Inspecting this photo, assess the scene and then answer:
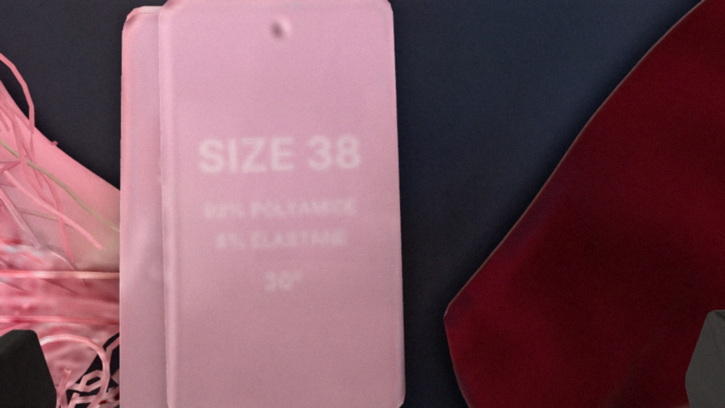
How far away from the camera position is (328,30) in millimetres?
152

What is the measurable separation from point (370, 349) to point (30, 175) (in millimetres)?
87

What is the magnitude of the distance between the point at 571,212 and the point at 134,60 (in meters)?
0.102

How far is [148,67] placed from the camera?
0.152 m

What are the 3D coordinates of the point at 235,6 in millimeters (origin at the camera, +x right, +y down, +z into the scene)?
(-26, -41, 151)

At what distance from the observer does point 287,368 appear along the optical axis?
0.149 meters

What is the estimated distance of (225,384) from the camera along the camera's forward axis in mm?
149

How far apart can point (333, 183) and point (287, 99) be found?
20 mm

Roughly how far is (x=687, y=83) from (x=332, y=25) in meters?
0.084

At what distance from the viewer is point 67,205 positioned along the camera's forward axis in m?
0.170

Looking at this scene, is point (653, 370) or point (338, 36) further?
point (653, 370)

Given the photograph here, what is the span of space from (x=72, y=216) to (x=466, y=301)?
3.65 inches

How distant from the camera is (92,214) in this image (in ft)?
0.558

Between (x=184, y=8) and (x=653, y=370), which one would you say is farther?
(x=653, y=370)

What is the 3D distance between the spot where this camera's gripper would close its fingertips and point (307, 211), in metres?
0.054

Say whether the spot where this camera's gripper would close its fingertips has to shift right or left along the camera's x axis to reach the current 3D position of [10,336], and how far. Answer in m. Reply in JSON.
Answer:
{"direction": "left", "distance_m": 0.046}

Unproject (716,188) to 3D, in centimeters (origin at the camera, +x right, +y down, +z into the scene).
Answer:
(8.2, -0.4, 17.1)

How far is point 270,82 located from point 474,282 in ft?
0.214

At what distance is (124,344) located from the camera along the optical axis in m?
0.150

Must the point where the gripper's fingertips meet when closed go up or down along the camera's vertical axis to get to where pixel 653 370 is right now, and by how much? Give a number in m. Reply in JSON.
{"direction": "down", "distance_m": 0.019}

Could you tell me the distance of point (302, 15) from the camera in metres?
0.151

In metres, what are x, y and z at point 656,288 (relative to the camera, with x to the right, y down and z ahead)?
(0.066, 0.019, 0.166)

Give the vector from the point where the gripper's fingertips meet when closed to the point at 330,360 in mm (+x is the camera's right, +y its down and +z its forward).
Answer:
(-7, 11, 48)

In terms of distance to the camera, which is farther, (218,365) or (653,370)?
(653,370)

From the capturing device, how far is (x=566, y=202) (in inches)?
6.73
